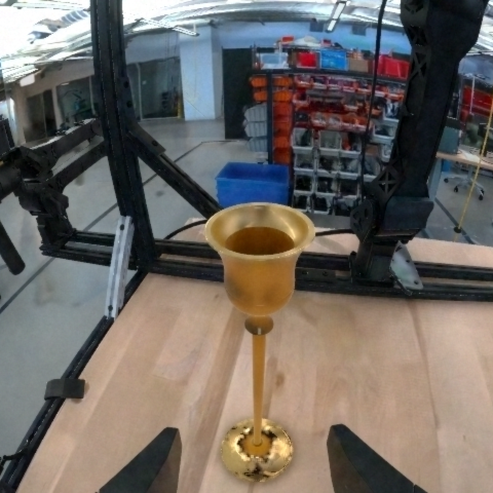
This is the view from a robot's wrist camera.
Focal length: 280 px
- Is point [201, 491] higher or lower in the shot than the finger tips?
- Point [201, 491] is lower in the shot.
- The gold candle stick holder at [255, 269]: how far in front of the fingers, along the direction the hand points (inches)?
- Roughly 0.4 in.
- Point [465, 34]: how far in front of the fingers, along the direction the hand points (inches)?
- Roughly 4.6 in.
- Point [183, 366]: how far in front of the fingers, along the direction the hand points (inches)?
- Roughly 8.2 in.
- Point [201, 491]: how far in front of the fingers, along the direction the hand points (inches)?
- Roughly 3.0 in.
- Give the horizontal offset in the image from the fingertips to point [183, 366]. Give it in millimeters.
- About 75 mm left, I think.
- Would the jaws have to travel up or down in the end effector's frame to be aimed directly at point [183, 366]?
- Shift down.
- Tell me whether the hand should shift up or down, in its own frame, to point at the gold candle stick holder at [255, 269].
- Go up.
